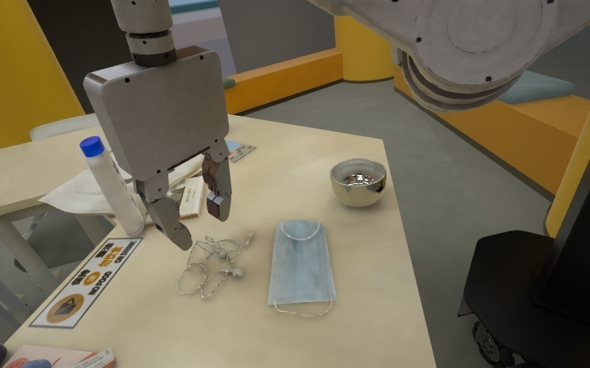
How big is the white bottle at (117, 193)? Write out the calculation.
Actual size ≈ 17.8 cm
Edges: (96, 155), (139, 233)
Size in the image = √((139 − 96)² + (233 − 155)²) = 89 px
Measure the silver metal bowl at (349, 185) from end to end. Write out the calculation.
Actual size ≈ 10.4 cm
Edges: (331, 182), (385, 182)
Size in the image = 385 − 331 = 54 px
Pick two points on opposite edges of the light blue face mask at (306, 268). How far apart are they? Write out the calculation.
Actual size ≈ 9.9 cm
Edges: (272, 265), (331, 271)
Size in the image = √((331 − 272)² + (271 − 265)²) = 59 px
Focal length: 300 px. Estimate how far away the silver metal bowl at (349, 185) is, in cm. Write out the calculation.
Depth = focal length × actual size / size in the image = 300 × 10.4 / 54 = 57.8 cm
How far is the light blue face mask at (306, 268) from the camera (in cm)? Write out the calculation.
Depth = focal length × actual size / size in the image = 300 × 9.9 / 59 = 50.3 cm
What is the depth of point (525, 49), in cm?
19.1
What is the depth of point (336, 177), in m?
0.64
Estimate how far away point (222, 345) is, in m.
0.40
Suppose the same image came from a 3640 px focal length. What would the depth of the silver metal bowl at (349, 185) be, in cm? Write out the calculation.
Depth = focal length × actual size / size in the image = 3640 × 10.4 / 54 = 701.0 cm
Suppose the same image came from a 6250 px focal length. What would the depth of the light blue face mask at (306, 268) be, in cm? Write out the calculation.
Depth = focal length × actual size / size in the image = 6250 × 9.9 / 59 = 1048.7 cm
